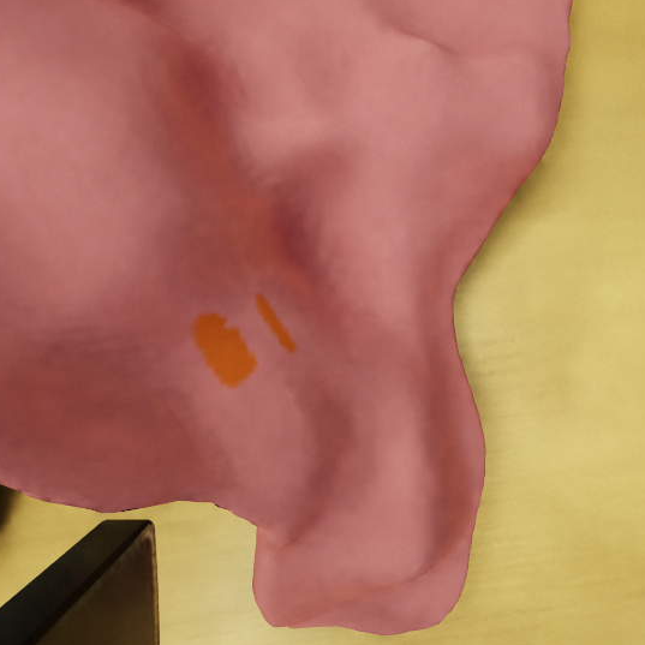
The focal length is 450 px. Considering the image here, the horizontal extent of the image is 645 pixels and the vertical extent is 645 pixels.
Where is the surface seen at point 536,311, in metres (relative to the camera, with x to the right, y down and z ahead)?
(0.067, -0.003, 0.133)

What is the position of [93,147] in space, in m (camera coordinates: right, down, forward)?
(-0.032, -0.025, 0.069)

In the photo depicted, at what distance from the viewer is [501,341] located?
5.28 inches

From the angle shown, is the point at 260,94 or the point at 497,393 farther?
the point at 497,393

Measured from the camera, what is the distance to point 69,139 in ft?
0.222

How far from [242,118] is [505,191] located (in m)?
0.069

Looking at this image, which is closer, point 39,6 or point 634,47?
point 39,6

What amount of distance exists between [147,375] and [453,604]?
99 mm

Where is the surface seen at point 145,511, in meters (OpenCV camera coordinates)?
(-0.053, 0.058, 0.144)

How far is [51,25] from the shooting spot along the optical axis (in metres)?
0.071

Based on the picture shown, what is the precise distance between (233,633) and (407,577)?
0.084 metres

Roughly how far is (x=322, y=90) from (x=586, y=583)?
0.167m

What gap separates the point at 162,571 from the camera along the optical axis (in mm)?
145

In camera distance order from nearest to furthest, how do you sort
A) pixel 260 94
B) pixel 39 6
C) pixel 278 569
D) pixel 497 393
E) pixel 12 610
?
pixel 12 610
pixel 39 6
pixel 278 569
pixel 260 94
pixel 497 393

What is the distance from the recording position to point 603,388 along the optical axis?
132 mm

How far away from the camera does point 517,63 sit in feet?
0.352

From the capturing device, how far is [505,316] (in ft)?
0.439

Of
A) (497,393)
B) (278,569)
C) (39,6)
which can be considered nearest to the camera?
(39,6)

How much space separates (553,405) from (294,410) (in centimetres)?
9.2

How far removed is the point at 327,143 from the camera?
0.348 feet

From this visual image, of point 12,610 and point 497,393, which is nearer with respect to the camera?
point 12,610

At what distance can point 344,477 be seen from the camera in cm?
9.1

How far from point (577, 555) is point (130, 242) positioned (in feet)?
0.505
